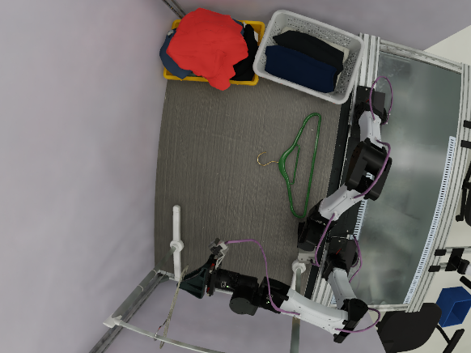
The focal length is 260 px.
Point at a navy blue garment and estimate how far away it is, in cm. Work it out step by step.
Location: (321, 75)
Opposite edges: (266, 56), (333, 80)
Size in pixels = √((333 − 266)² + (80 − 56)²) = 71 px
Physical size ≈ 25.6 cm
Distance = focal length × physical size ÷ size in pixels = 260 × 25.6 ÷ 71 = 93.7 cm
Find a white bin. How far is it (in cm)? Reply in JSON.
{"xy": [342, 93], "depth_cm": 88.4}
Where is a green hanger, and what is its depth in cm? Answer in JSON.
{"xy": [286, 151], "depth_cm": 97.7}
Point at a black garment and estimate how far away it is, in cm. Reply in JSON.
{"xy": [323, 55], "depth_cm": 89.7}
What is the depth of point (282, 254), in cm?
101.0
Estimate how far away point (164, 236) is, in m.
1.030
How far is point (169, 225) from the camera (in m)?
1.026
